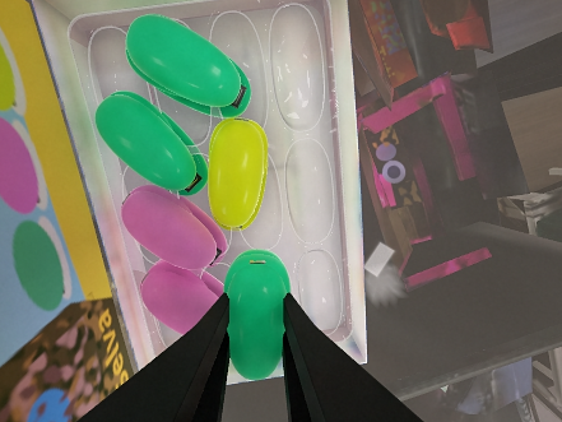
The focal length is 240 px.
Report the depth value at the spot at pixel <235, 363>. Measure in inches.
Maybe 3.8 in.
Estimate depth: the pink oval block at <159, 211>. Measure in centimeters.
Roughly 11.1 cm from the viewpoint.
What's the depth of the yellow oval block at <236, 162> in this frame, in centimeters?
Around 10.8 cm.
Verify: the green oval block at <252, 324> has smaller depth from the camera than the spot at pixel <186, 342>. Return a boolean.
False
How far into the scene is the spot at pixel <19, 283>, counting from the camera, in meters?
Depth: 0.072 m.
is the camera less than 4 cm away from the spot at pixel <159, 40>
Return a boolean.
False
